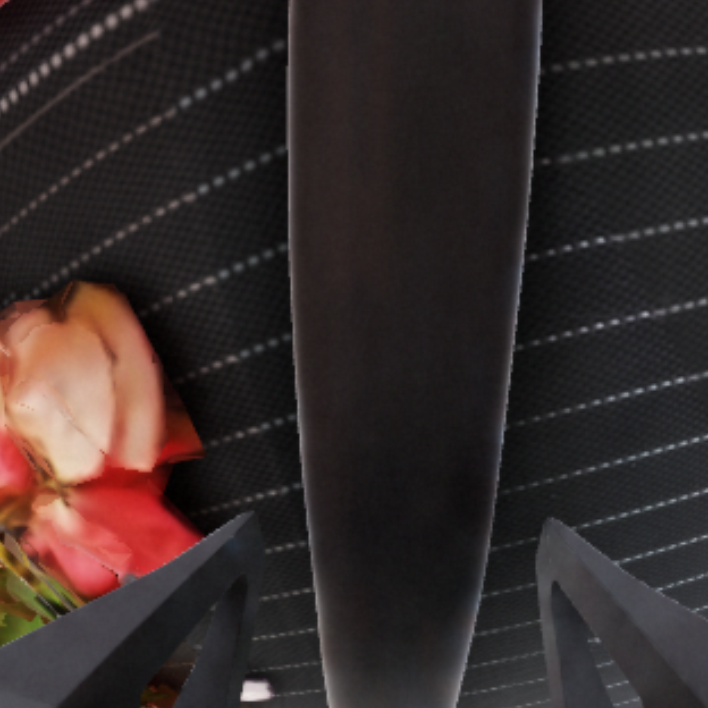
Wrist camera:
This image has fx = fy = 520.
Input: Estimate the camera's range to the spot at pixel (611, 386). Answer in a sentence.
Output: The spot at pixel (611, 386) appears at a camera distance of 119mm.
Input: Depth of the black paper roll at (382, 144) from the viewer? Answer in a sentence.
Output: Seen from the camera, the black paper roll at (382, 144) lies at a depth of 78mm.
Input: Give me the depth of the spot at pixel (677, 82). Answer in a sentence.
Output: The picture puts the spot at pixel (677, 82) at a depth of 90mm.
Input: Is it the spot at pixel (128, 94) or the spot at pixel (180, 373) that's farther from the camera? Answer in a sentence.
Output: Of the spot at pixel (128, 94) and the spot at pixel (180, 373), the more remote from the camera is the spot at pixel (180, 373).
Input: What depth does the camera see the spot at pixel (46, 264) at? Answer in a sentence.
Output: Along the camera's viewing axis, the spot at pixel (46, 264) is 121mm out.
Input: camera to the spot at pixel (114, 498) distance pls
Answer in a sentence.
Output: The z-distance from the camera to the spot at pixel (114, 498) is 130mm.
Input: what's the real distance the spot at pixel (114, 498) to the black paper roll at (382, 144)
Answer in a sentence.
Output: The Euclidean distance from the spot at pixel (114, 498) to the black paper roll at (382, 144) measures 112mm.
